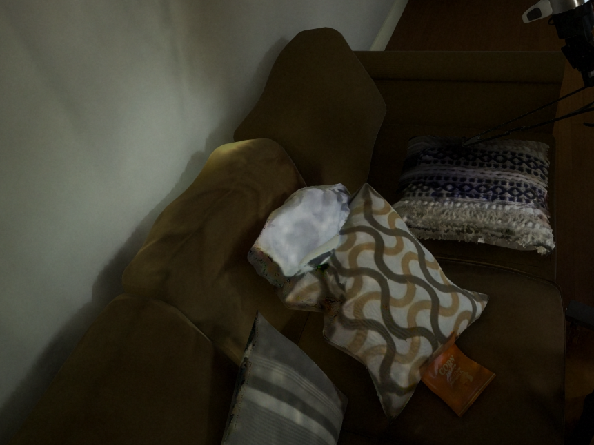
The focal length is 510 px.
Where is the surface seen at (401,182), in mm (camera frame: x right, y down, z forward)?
(329, -127, 1594)

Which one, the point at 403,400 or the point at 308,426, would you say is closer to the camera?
the point at 308,426

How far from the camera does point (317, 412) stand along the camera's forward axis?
111.2cm

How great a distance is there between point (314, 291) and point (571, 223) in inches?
56.46

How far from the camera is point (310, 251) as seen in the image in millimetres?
1243

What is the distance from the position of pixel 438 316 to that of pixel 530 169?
59.6 centimetres

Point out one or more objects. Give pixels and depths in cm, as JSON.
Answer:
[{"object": "grey striped pillow", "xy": [288, 415], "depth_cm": 104.4}, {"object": "patterned woven furnishing", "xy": [438, 206], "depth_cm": 145.2}, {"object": "wavy patterned pillow", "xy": [385, 293], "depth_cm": 119.3}, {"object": "dark clothes hanger", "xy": [471, 142], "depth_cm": 115.2}, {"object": "orange packet", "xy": [453, 379], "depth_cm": 120.5}, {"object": "white cloth", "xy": [295, 236], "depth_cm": 124.0}]

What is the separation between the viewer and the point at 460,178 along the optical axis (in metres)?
1.51

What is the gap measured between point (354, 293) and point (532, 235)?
0.53 meters

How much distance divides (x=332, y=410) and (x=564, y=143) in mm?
1971

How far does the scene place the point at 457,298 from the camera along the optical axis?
1259 mm

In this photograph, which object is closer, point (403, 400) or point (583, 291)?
point (403, 400)

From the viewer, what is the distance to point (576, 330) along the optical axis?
67.73 inches

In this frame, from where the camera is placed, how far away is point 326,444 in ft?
3.63

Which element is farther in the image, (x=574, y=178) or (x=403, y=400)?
(x=574, y=178)

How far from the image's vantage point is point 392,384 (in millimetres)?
1161

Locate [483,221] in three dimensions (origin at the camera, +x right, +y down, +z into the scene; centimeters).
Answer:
(50.8, -0.3, 139.1)

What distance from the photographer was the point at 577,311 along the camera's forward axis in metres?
1.71
